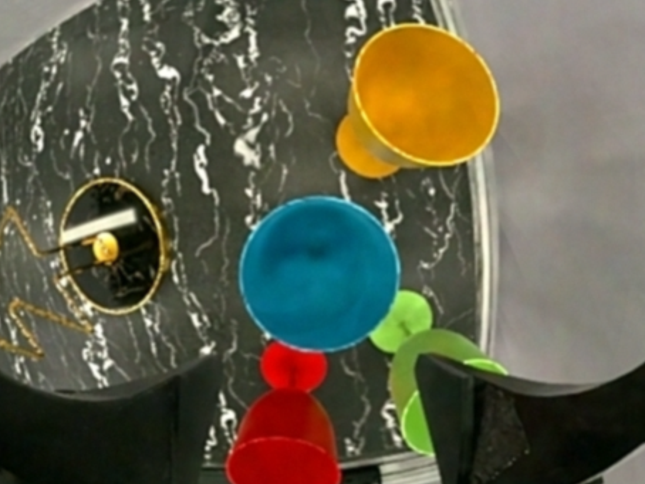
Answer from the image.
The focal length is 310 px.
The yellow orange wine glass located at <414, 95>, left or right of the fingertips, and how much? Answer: right 0.071 m
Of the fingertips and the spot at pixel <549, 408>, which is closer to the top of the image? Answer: the fingertips
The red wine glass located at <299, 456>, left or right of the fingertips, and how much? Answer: left 0.021 m
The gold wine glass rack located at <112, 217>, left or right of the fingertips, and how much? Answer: left 0.229 m
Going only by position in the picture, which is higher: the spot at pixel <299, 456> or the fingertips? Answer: the fingertips
